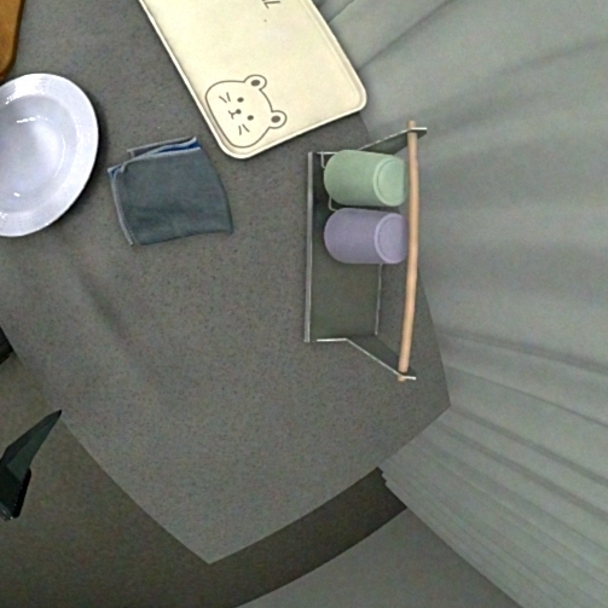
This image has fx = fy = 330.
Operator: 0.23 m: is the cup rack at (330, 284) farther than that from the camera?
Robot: yep
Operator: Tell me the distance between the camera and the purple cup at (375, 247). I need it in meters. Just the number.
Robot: 0.392
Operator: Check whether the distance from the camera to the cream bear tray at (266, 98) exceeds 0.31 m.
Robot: yep
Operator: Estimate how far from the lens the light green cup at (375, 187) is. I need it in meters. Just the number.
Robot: 0.372
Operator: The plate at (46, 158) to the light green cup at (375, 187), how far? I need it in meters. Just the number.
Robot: 0.435
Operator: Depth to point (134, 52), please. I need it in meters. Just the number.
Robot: 0.336
